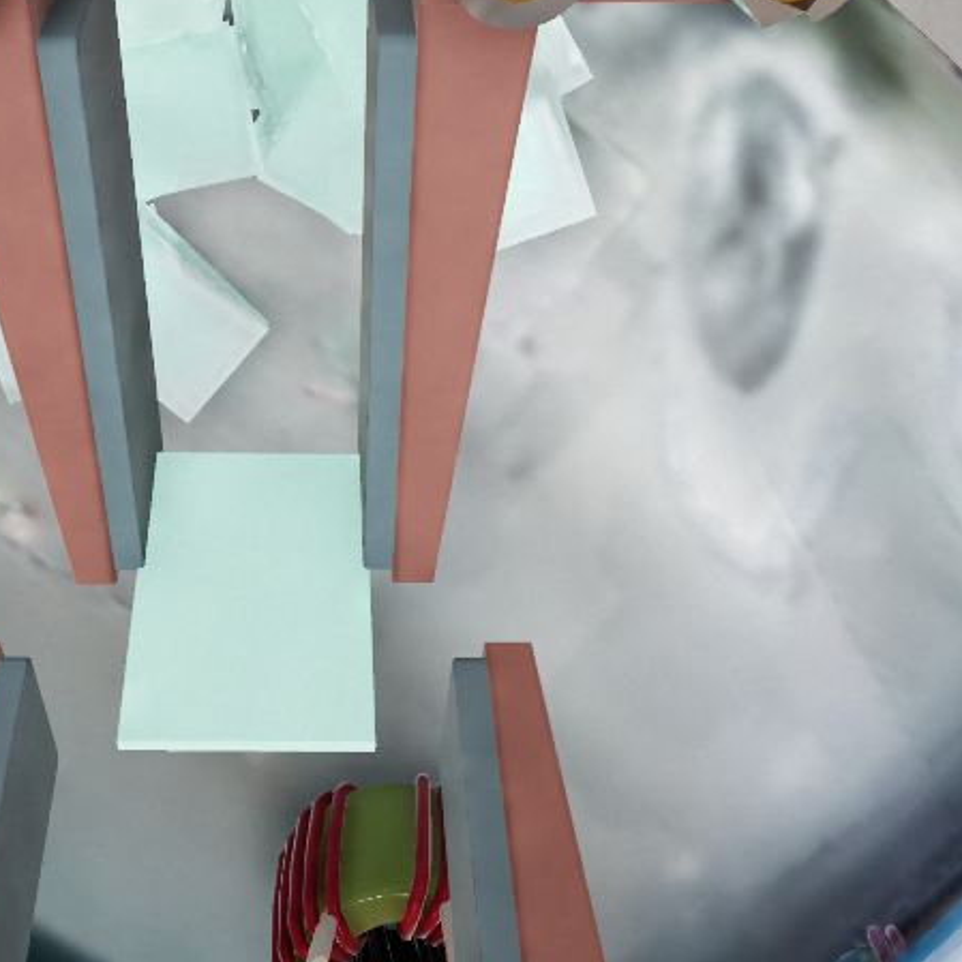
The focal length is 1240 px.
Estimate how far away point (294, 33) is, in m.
0.205
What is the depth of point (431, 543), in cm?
12.4
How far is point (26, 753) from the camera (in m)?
0.112
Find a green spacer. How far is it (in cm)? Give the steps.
Location: (256, 622)
Endpoints: (133, 600), (370, 603)
Size in pixels = sqrt((370 - 133)**2 + (603 - 600)**2) = 237 px
Physical size ~ 2.4 cm
Depth = focal length * physical size / size in pixels = 1240 * 2.4 / 237 = 12.6 cm
